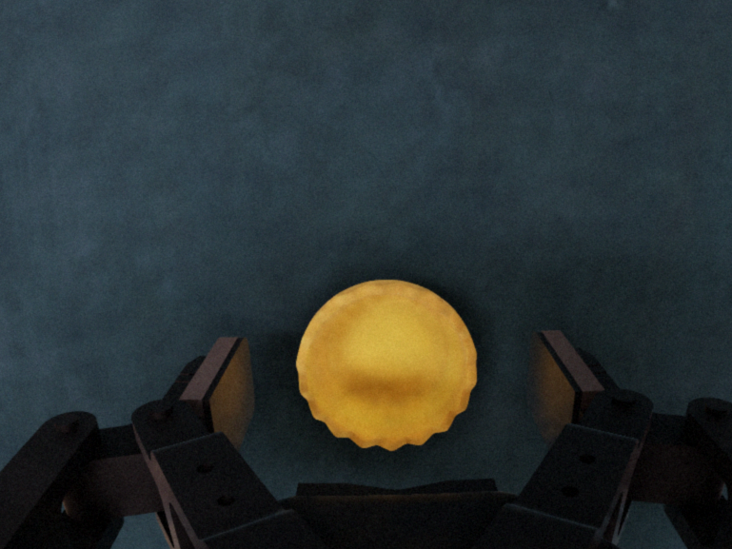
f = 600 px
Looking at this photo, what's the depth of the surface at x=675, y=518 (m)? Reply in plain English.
Approximately 0.101 m.
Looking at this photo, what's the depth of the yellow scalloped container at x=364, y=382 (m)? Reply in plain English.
Approximately 0.171 m.
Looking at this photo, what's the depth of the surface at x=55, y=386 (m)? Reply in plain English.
Approximately 0.178 m.
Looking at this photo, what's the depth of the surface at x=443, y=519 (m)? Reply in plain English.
Approximately 0.078 m.
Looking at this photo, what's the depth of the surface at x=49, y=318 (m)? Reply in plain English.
Approximately 0.172 m.
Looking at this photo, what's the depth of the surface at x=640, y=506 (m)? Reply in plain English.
Approximately 0.188 m.
